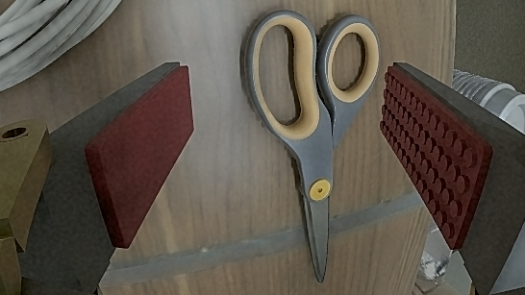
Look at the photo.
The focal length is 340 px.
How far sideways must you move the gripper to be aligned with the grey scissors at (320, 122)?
Just about 2.1 cm right.
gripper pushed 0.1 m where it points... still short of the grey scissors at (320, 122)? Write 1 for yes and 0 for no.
0
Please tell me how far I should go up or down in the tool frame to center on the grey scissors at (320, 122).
Go 4.0 cm down.
